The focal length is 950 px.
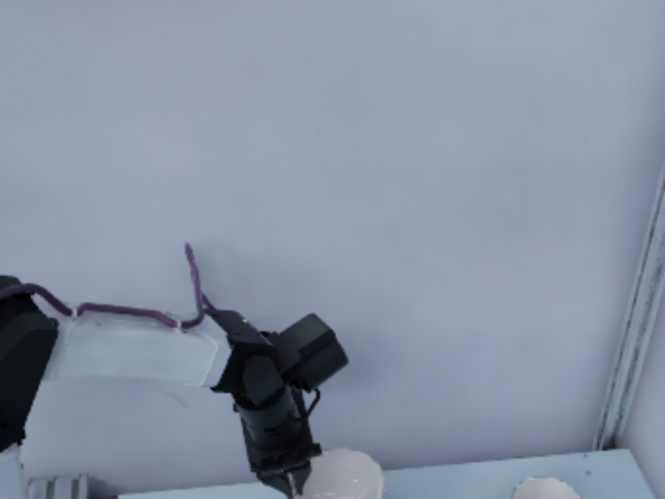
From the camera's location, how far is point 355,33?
98.9 cm

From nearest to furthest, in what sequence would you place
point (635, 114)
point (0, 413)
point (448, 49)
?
point (0, 413) < point (448, 49) < point (635, 114)

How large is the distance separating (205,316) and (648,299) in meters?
0.605

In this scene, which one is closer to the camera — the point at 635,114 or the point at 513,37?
the point at 513,37

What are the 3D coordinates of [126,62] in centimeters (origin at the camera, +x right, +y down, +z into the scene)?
(-20.1, -18.3, 97.8)

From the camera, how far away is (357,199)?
1096 mm

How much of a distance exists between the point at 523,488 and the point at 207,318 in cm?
45.2

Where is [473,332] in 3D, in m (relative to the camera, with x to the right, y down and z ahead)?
(0.184, 0.108, 1.226)

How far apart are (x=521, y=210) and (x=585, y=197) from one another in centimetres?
8.1

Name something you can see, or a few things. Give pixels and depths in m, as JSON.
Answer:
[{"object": "white bowl", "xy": [340, 484], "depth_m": 1.175}]

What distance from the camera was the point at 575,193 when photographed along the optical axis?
44.45 inches

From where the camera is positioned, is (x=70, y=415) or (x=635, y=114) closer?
(x=635, y=114)

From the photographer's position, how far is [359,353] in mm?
1220

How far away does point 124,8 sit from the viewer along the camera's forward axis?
37.37 inches

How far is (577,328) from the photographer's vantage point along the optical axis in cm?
124.7

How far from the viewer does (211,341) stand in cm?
88.8

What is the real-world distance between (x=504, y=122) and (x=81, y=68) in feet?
1.466

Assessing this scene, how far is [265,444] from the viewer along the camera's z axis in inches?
40.96
